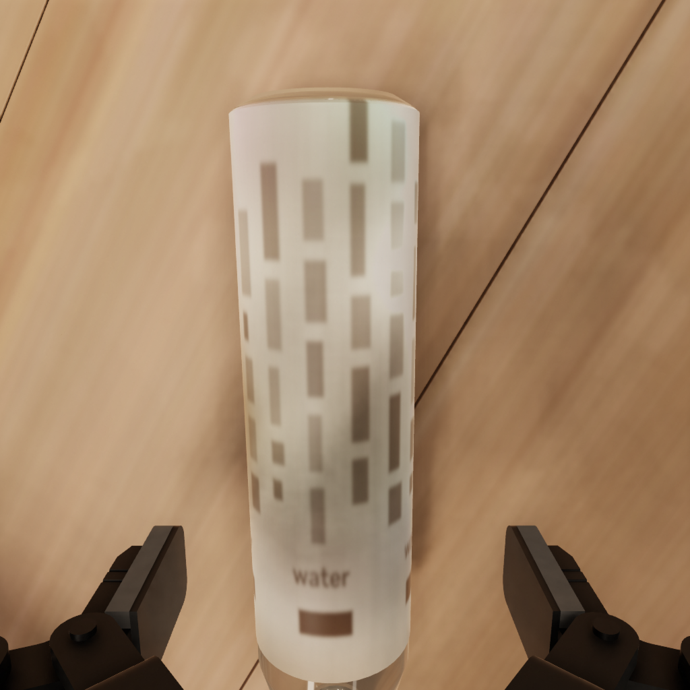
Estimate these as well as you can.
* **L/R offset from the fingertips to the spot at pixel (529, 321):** Right: 6.0 centimeters
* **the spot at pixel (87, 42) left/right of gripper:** Left
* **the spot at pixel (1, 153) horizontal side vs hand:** Left
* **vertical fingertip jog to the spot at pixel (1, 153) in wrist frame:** Up: 10.6 centimeters
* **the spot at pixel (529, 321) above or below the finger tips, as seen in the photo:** Above
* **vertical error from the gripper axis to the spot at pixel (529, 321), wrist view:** Up: 5.4 centimeters
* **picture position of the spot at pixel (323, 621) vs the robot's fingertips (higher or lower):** Lower
